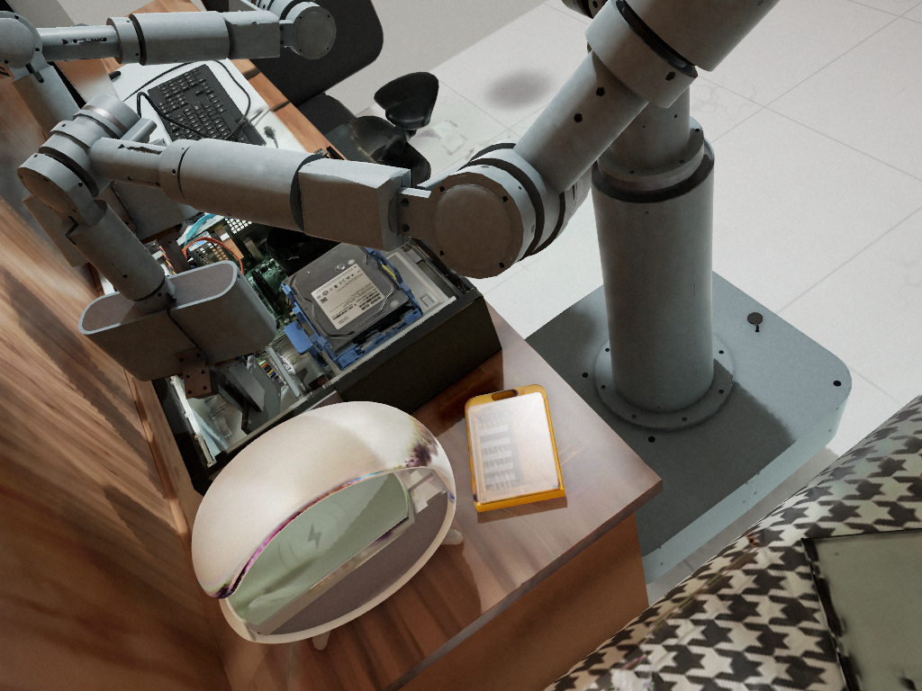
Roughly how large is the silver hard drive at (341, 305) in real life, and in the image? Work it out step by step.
True size: about 11.7 cm
Opposite edges: (310, 326), (396, 269)
Size in pixels = sqrt((396 - 310)^2 + (326 - 269)^2) = 103 px
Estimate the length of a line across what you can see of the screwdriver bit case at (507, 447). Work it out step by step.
True size: about 9.4 cm
Opposite edges: (469, 455), (555, 438)
Size in pixels = sqrt((555 - 469)^2 + (455 - 438)^2) = 88 px
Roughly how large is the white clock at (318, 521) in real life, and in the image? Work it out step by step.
True size: about 20.8 cm
Opposite edges: (218, 599), (432, 434)
Size in pixels = sqrt((432 - 218)^2 + (599 - 434)^2) = 270 px
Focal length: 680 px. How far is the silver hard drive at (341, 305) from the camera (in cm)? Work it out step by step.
Distance from the camera = focal length * true size / size in pixels = 680 * 11.7 / 103 = 77.2 cm
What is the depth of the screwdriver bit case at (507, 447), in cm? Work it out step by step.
Distance from the camera = focal length * true size / size in pixels = 680 * 9.4 / 88 = 72.6 cm
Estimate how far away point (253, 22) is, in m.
0.808
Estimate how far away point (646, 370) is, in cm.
115.3
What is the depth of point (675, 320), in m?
1.044
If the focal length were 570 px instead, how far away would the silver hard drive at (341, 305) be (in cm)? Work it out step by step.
Distance from the camera = focal length * true size / size in pixels = 570 * 11.7 / 103 = 64.7 cm
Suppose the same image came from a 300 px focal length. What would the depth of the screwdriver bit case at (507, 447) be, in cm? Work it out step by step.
Distance from the camera = focal length * true size / size in pixels = 300 * 9.4 / 88 = 32.0 cm
